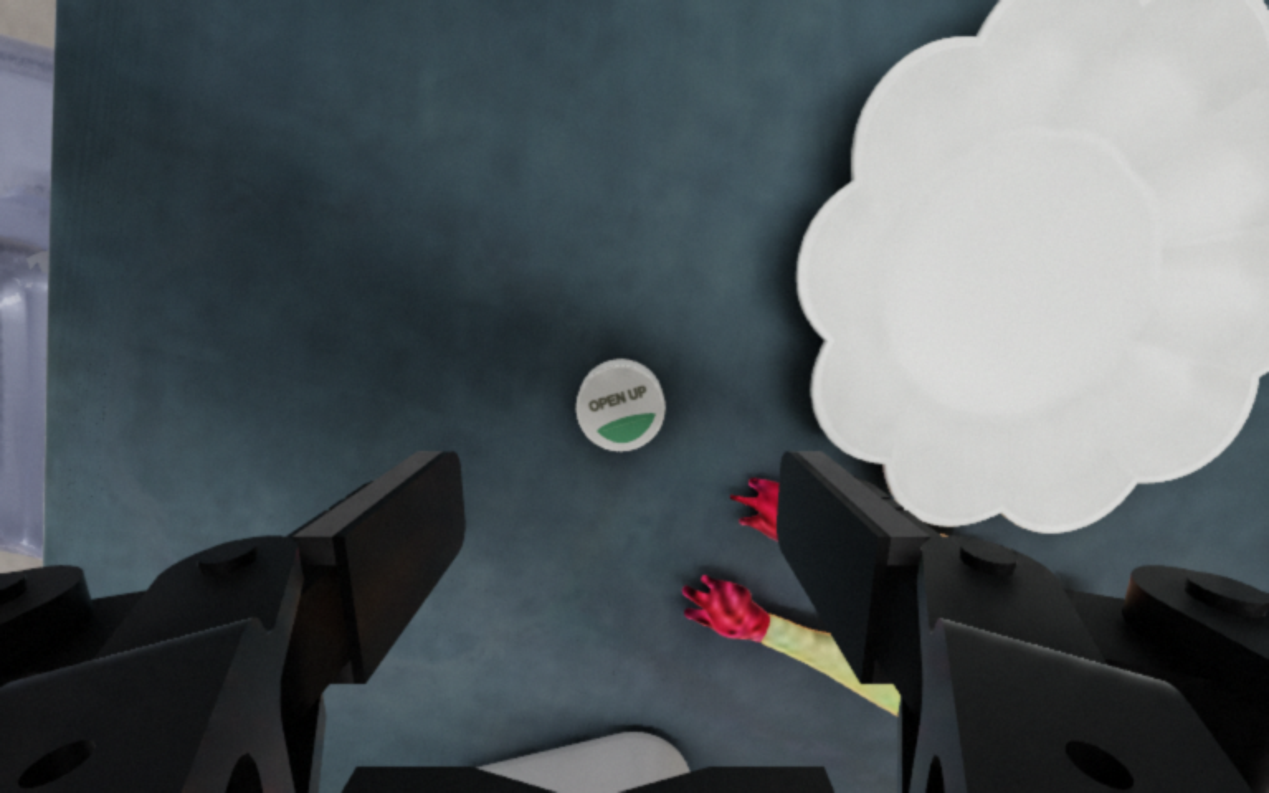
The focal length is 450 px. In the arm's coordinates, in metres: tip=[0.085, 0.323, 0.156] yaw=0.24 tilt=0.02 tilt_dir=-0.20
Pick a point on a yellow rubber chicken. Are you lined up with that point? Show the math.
Yellow rubber chicken: pixel (747, 618)
Going straight down, the gripper lands at: (622, 418)
Gap right in the picture ≈ 0.047 m
Gap up in the picture ≈ -0.077 m
Picture right, in the arm's axes = (cos(yaw), sin(yaw)) = (cos(0.24), sin(0.24)) = (0.971, 0.238)
Picture up, in the arm's axes = (-sin(yaw), cos(yaw)) = (-0.238, 0.971)
Move = gap right · picture right + gap up · picture up = 0.047 · (0.971, 0.238) + (-0.077) · (-0.238, 0.971) = (0.064, -0.064) m
Goal = tip + move = (0.085, 0.323) + (0.064, -0.064) = (0.149, 0.259) m
Distance to move = √(0.064² + (-0.064)²) = 0.091 m
Lined up (within 0.02 m)? 0.091 ≥ 0.02, so no
